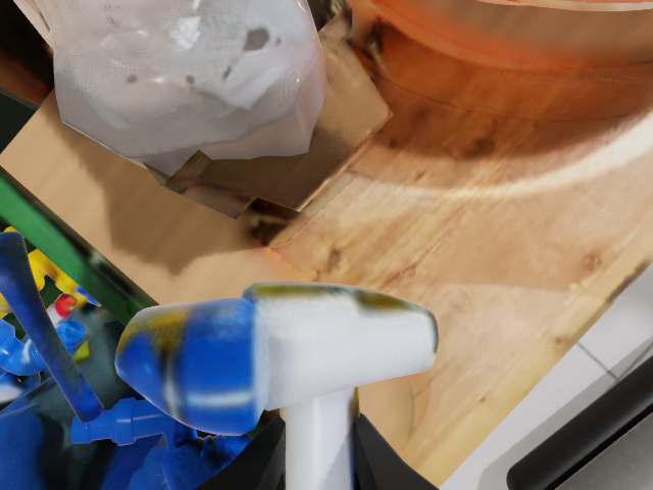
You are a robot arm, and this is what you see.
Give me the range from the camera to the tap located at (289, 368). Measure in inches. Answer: 3.4 inches
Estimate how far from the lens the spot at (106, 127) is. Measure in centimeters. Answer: 16.8 centimeters
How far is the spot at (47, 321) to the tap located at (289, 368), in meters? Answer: 0.045 meters
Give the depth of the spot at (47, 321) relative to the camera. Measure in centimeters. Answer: 7.1 centimeters
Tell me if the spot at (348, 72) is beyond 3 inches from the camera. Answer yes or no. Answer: yes
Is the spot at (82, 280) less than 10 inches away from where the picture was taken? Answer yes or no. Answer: yes
